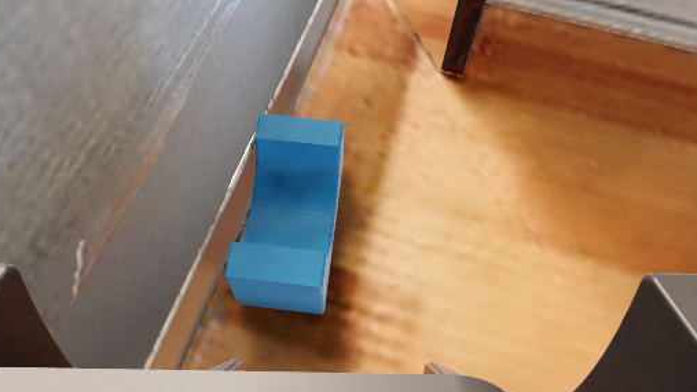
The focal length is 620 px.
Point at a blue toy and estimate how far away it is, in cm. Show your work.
Pixel: (294, 260)
Edge pixels: (272, 307), (296, 117)
Size in the image = sqrt((296 - 272)**2 + (307 - 117)**2) = 192 px
Real size ~ 6.4 cm
Depth = focal length * real size / size in the image = 620 * 6.4 / 192 = 20.7 cm
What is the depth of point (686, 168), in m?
0.242
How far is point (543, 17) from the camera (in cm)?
28.3
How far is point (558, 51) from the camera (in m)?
0.273
